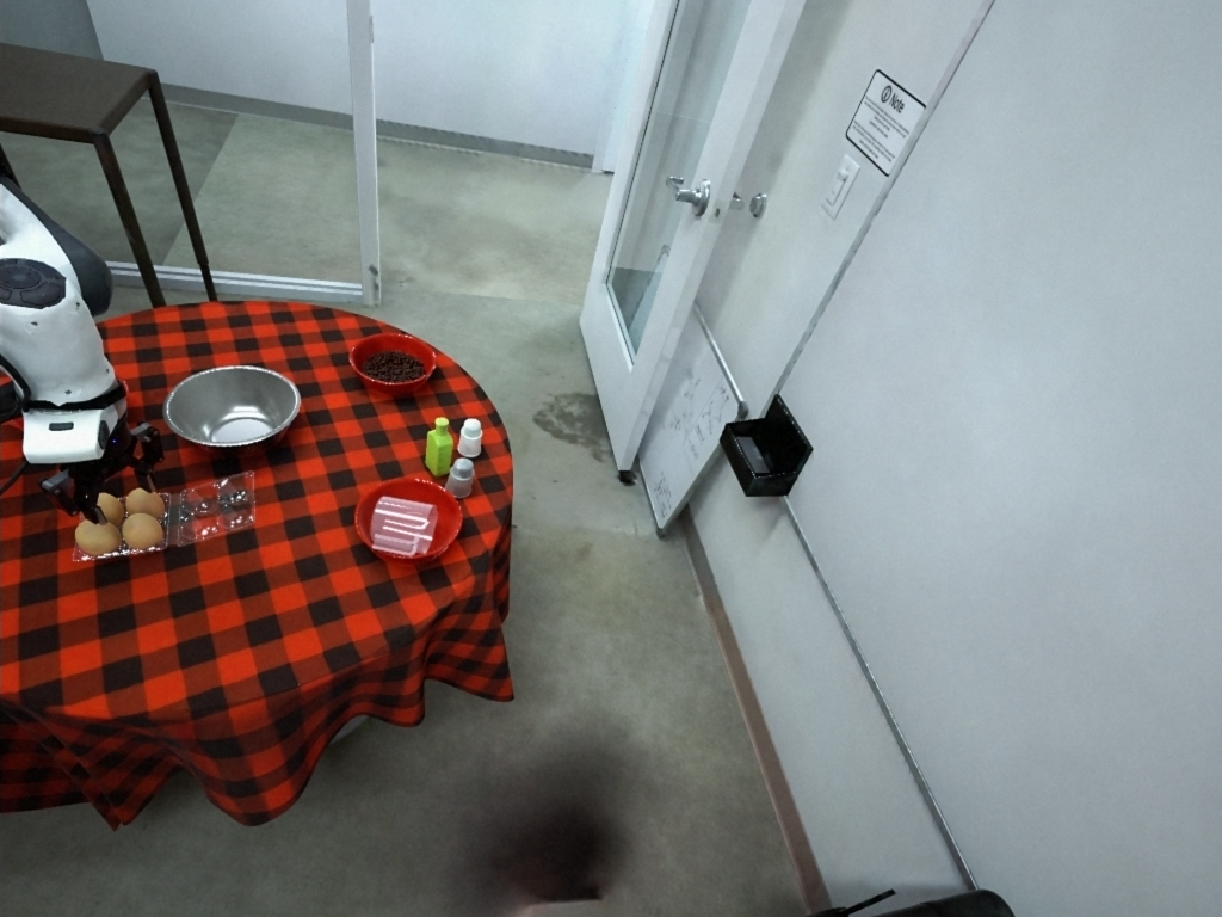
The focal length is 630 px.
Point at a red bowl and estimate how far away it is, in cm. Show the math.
Pixel: (406, 340)
Endpoints: (350, 364), (435, 364)
Size in the image = 435 - 350 = 85 px
Actual size ~ 15.9 cm
Depth = focal length * actual size / size in the image = 630 * 15.9 / 85 = 117.8 cm
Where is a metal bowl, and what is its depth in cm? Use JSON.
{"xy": [230, 398], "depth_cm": 111.7}
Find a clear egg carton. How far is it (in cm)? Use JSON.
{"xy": [227, 494], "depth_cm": 97.3}
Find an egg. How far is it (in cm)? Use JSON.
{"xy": [90, 531], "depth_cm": 84.9}
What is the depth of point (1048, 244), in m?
0.920
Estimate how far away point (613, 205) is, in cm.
240.5
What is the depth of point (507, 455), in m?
1.212
